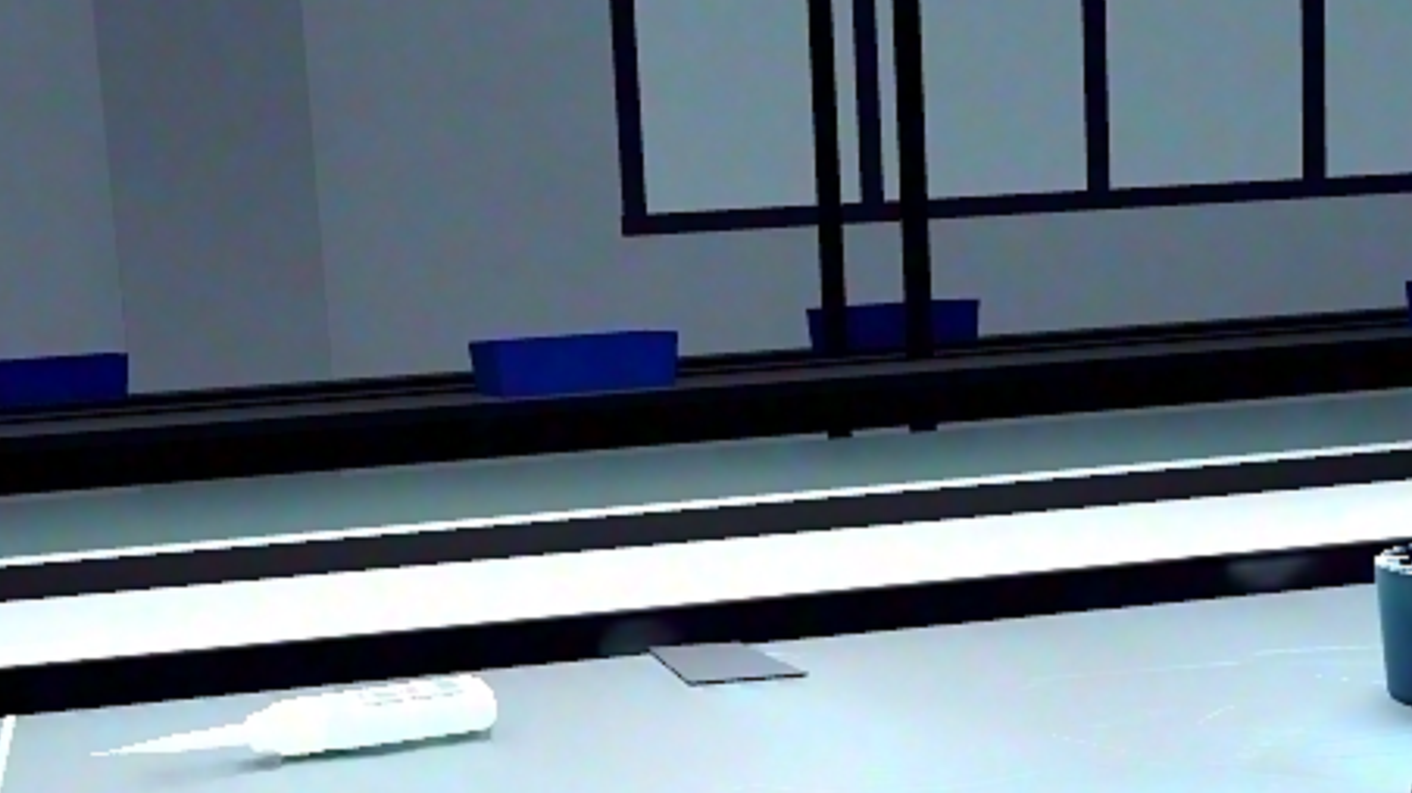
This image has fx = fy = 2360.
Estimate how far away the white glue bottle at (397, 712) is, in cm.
103.7
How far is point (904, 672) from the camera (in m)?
1.141
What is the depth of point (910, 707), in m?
1.054
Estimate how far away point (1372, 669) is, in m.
1.078
